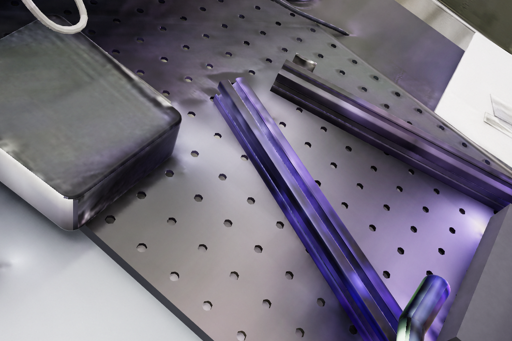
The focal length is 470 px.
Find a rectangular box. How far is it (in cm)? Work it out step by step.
Position in the image: (71, 110)
Edge pixels: (3, 183), (105, 51)
Size in the image = √((105 − 3)² + (183 − 51)²) = 167 px
Real size ≈ 10.1 cm
Depth = focal length × real size ÷ size in the image = 470 × 10.1 ÷ 167 = 28.4 cm
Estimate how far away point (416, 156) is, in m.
0.387
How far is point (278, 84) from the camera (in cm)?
38.4
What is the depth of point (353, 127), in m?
0.383
